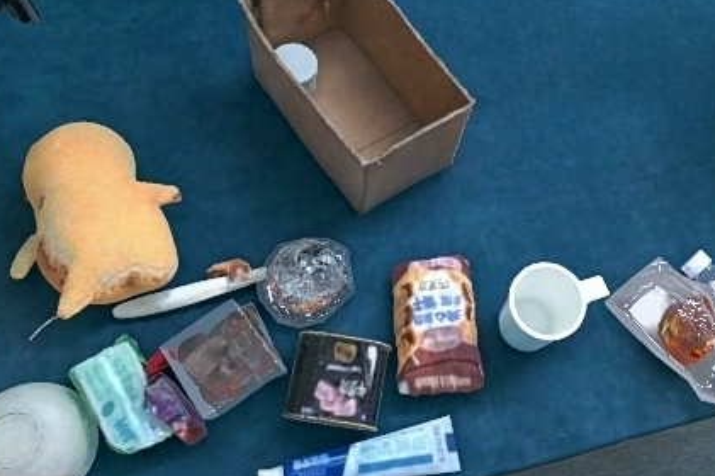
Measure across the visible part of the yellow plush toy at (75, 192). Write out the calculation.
Physical span ~ 18.6 cm
Endpoints: (51, 131), (118, 300)
Span in pixels = sqrt((118 - 51)**2 + (300 - 131)**2) = 182 px
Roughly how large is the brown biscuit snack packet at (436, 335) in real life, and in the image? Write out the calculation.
Physical span ~ 14.1 cm
Endpoints: (432, 258), (440, 392)
Span in pixels = sqrt((440 - 432)**2 + (392 - 258)**2) = 134 px
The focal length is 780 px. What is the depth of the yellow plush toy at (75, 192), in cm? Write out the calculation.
Depth = focal length * physical span / span in pixels = 780 * 18.6 / 182 = 79.7 cm
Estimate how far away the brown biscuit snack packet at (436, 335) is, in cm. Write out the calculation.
Depth = focal length * physical span / span in pixels = 780 * 14.1 / 134 = 82.1 cm
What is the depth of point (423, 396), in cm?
83.8
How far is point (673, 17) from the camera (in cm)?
106.9
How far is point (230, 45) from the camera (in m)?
0.957
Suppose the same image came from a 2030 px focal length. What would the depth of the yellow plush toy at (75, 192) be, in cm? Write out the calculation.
Depth = focal length * physical span / span in pixels = 2030 * 18.6 / 182 = 207.5 cm
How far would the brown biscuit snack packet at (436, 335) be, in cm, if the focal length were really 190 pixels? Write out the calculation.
Depth = focal length * physical span / span in pixels = 190 * 14.1 / 134 = 20.0 cm
